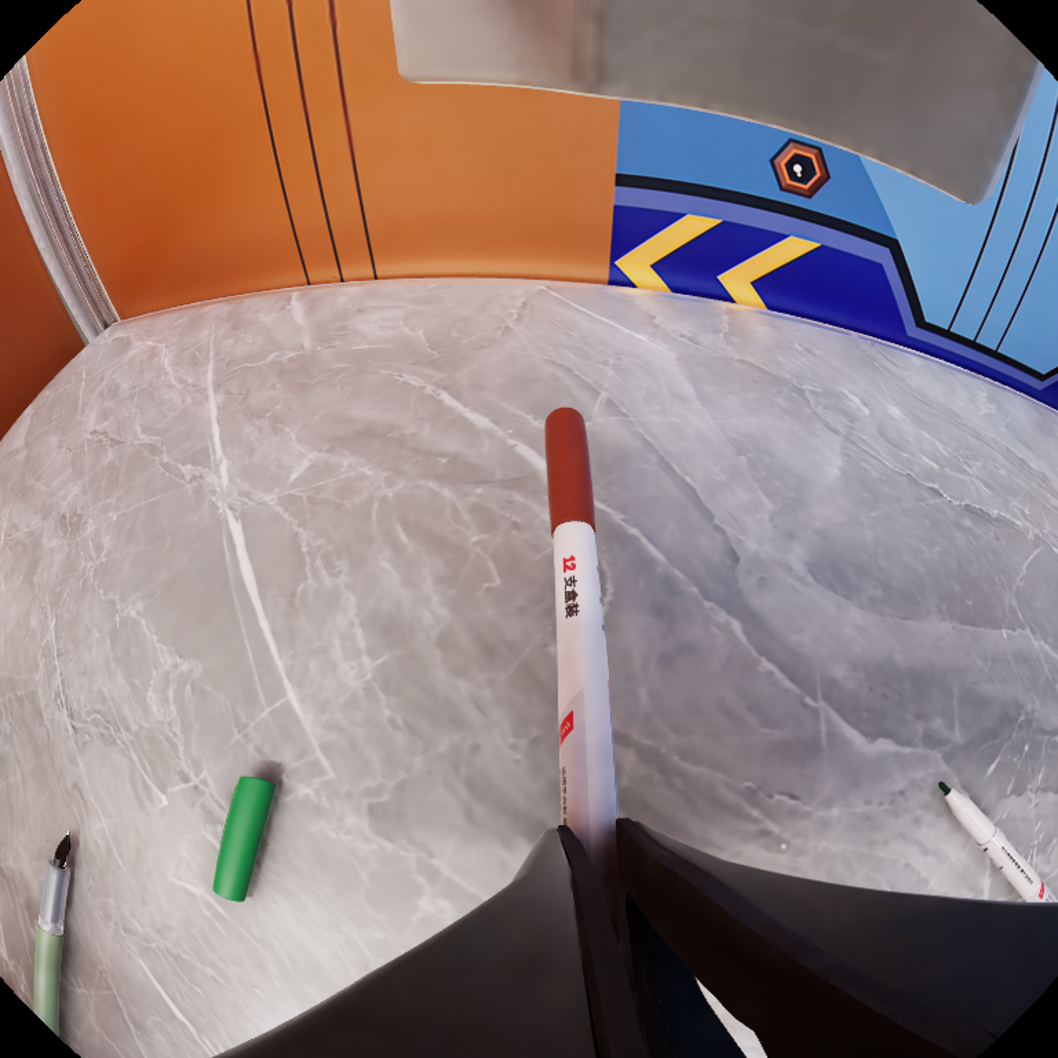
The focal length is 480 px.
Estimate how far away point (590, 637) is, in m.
0.09
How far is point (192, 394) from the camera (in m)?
0.25
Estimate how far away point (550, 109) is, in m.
0.24
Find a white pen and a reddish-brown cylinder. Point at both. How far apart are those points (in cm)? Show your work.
White pen: pixel (593, 747), depth: about 7.8 cm
Reddish-brown cylinder: pixel (565, 434), depth: about 12.7 cm
Offset in the image plane: about 6.4 cm
Depth offset = 12.7 - 7.8 = 4.9 cm
Straight-line distance = sqrt(offset in the image plane^2 + depth offset^2) = sqrt(6.4^2 + 4.9^2) = 8.1 cm
